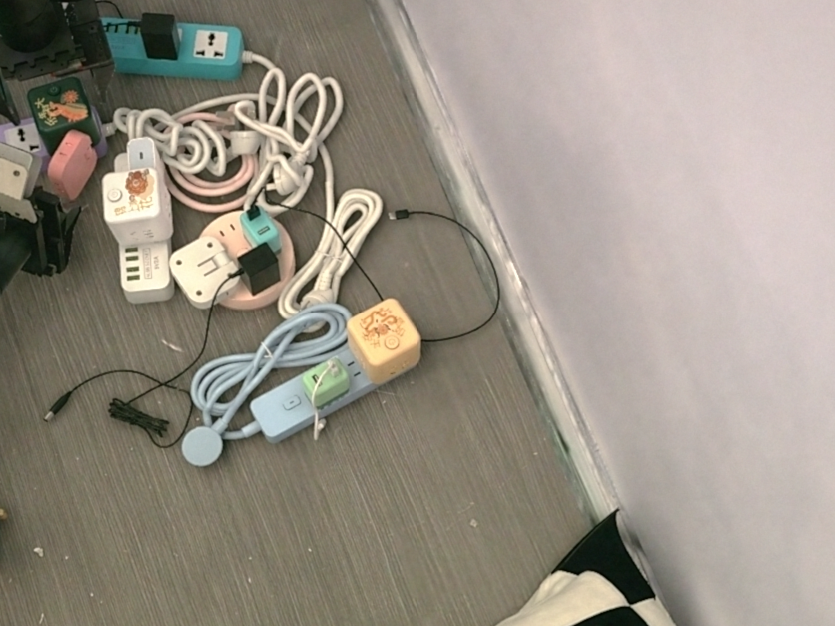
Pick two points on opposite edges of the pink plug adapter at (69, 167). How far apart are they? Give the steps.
Physical size ~ 6.7 cm
Endpoints: (55, 191), (88, 136)
Size in the image = sqrt((88 - 55)**2 + (191 - 136)**2) = 64 px
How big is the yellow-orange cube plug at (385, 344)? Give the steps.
Physical size ~ 7.5 cm
Endpoints: (366, 309), (401, 372)
Size in the image = sqrt((401 - 366)**2 + (372 - 309)**2) = 72 px
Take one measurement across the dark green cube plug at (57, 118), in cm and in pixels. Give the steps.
Physical size ~ 5.7 cm
Endpoints: (35, 126), (90, 107)
Size in the image = sqrt((90 - 35)**2 + (126 - 107)**2) = 58 px
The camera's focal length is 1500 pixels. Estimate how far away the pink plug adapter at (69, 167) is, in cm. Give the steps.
Depth = focal length * physical size / size in the image = 1500 * 6.7 / 64 = 157.0 cm
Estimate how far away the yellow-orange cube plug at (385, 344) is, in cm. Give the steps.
Depth = focal length * physical size / size in the image = 1500 * 7.5 / 72 = 156.2 cm
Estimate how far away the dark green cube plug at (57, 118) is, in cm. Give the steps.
Depth = focal length * physical size / size in the image = 1500 * 5.7 / 58 = 147.4 cm
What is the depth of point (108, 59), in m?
1.463
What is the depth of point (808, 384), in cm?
93.7
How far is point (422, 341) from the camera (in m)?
1.544
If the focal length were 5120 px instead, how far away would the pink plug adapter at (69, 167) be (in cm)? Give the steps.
Depth = focal length * physical size / size in the image = 5120 * 6.7 / 64 = 536.0 cm
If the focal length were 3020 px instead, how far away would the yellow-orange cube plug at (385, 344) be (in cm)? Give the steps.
Depth = focal length * physical size / size in the image = 3020 * 7.5 / 72 = 314.6 cm
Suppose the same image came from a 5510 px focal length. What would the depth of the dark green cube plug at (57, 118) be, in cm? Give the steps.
Depth = focal length * physical size / size in the image = 5510 * 5.7 / 58 = 541.5 cm
